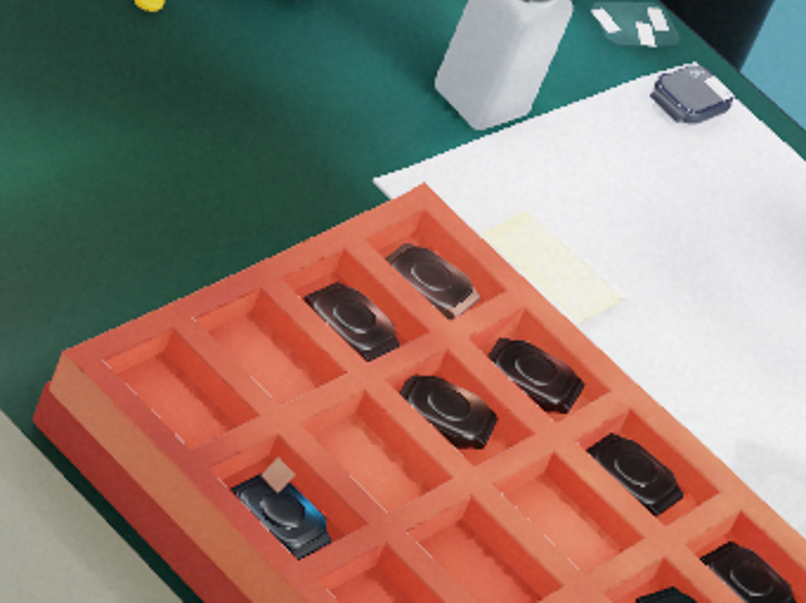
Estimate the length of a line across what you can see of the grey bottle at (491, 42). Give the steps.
True span: about 6.3 cm
Edge pixels: (456, 28), (548, 67)
Span in pixels = sqrt((548 - 456)^2 + (67 - 28)^2) = 100 px
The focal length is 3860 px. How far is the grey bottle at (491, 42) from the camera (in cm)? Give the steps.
Distance = focal length * true span / span in pixels = 3860 * 6.3 / 100 = 243.2 cm
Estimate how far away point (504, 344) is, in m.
2.177
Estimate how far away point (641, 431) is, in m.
2.159
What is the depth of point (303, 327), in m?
2.121
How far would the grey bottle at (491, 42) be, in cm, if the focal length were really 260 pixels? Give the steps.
Distance = focal length * true span / span in pixels = 260 * 6.3 / 100 = 16.4 cm
